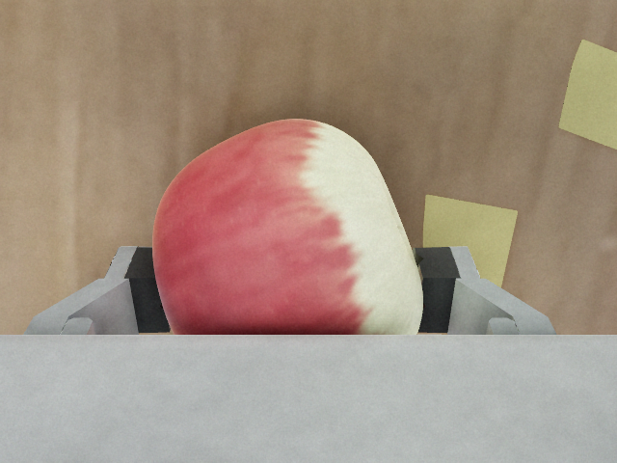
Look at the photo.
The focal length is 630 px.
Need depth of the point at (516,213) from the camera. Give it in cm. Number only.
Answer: 21.4
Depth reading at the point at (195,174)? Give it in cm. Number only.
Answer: 14.7
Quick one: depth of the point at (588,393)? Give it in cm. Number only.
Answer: 11.2
